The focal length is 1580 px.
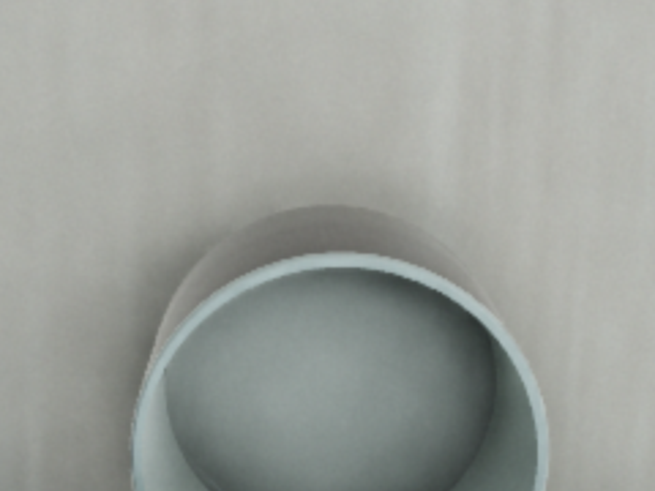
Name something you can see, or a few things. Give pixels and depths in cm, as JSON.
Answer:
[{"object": "cup", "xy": [413, 475], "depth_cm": 25.9}]

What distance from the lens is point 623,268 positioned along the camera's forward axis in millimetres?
258

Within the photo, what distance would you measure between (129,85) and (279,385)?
0.054 m

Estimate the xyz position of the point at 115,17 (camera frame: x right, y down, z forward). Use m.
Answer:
(-0.033, -0.036, 0.245)

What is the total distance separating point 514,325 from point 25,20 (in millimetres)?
92

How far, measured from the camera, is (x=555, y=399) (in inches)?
10.33

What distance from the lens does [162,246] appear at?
25.3cm

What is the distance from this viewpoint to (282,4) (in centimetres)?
24.6

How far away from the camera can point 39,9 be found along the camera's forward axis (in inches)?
9.62

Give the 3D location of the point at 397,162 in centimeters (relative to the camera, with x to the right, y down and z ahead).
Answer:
(1.1, -1.3, 25.2)

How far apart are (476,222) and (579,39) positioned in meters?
0.033

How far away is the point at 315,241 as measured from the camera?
8.75 inches

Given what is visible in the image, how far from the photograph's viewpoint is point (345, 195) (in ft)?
0.830

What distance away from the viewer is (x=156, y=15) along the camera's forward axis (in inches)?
9.66

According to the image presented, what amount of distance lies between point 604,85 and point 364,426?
0.218ft
